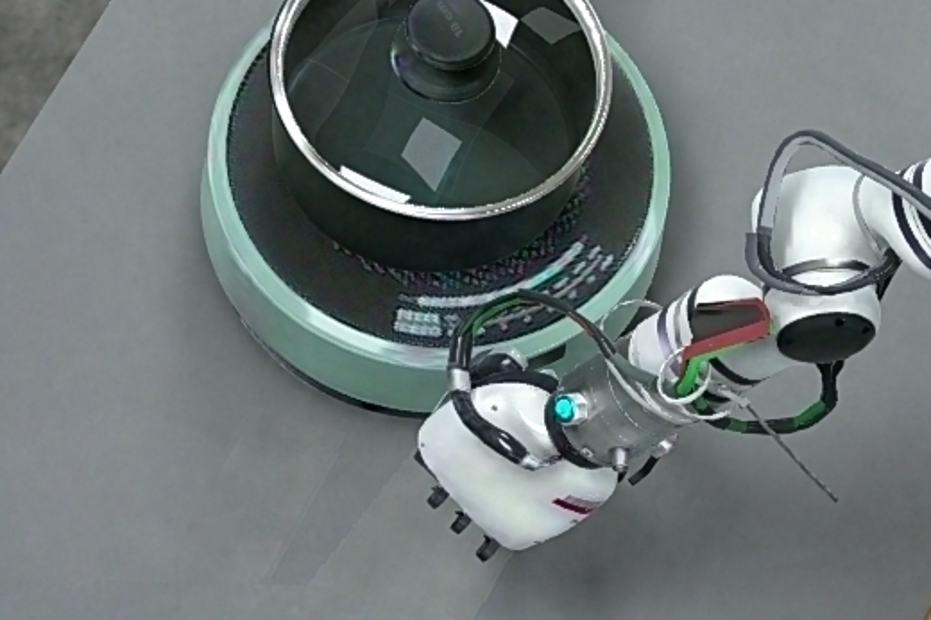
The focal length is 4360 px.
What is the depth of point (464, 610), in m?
2.450
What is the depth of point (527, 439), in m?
2.293
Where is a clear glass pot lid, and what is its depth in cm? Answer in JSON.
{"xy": [378, 40], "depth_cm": 243.7}
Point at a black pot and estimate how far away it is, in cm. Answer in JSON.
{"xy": [473, 249], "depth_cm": 245.3}
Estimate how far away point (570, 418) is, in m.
2.254
